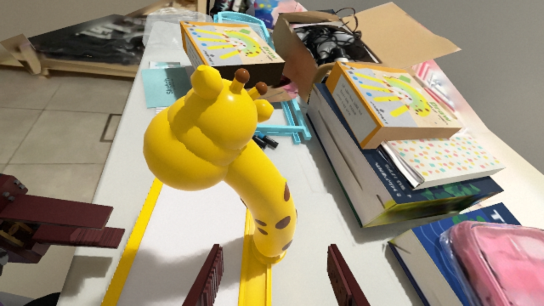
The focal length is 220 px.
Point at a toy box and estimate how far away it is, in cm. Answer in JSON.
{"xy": [377, 116], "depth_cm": 37.0}
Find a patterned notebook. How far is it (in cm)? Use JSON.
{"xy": [461, 152], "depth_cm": 42.1}
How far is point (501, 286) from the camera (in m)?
0.261
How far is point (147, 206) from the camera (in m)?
0.248
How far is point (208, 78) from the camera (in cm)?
9.7
